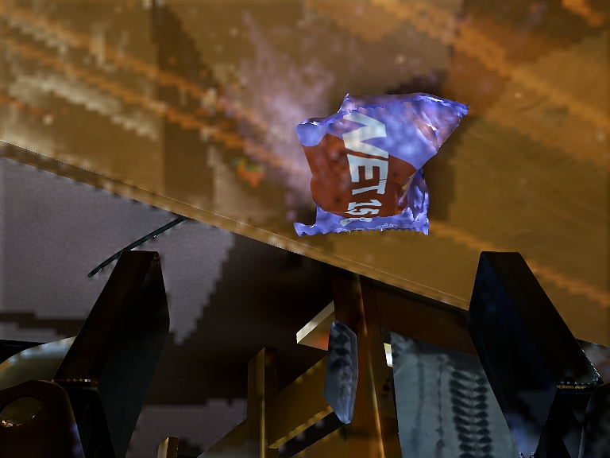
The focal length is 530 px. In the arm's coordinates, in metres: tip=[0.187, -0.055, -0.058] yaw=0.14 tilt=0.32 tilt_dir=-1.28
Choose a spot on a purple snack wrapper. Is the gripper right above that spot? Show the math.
Purple snack wrapper: pixel (364, 179)
Where the gripper would land: (309, 150)
Offset right in the picture: about 0.016 m
Offset up in the picture: about -0.008 m
Picture right, in the arm's axes = (cos(yaw), sin(yaw)) = (cos(0.14), sin(0.14)) = (0.990, 0.140)
Picture up, in the arm's axes = (-sin(yaw), cos(yaw)) = (-0.140, 0.990)
Move = offset right * picture right + offset up * picture up = 0.016 * (0.990, 0.140) + (-0.008) * (-0.140, 0.990) = (0.017, -0.006) m
Target = tip + move = (0.187, -0.055) + (0.017, -0.006) = (0.204, -0.061) m
Distance to move = sqrt(0.017^2 + (-0.006)^2) = 0.018 m
Lined up (within 0.02 m)? 0.018 < 0.02, so yes
